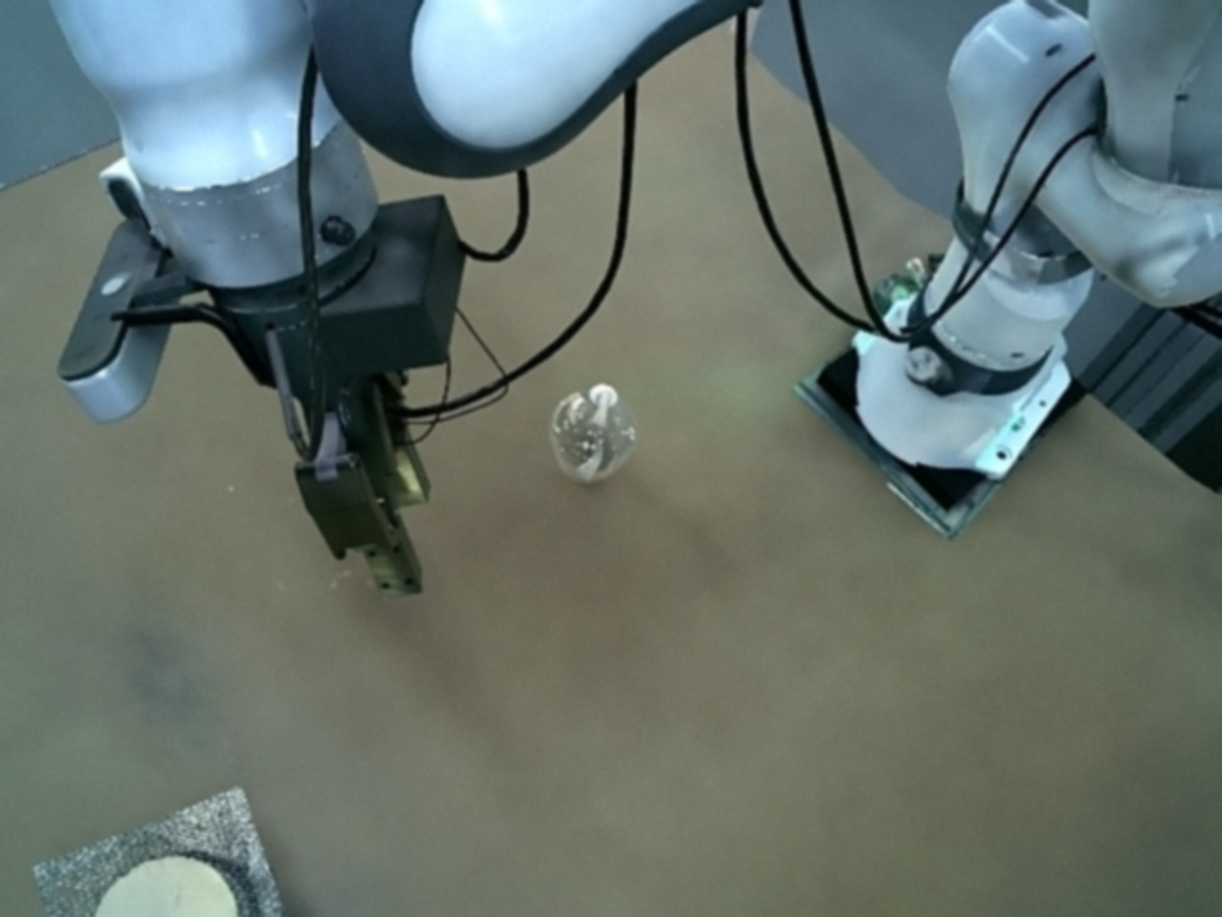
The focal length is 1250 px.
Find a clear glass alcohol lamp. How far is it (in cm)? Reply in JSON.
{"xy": [589, 442], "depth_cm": 102.8}
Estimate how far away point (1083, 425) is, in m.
1.20
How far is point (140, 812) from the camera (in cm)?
88.8
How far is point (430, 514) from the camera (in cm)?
104.3
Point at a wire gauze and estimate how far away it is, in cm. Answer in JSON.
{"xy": [178, 896], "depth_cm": 74.2}
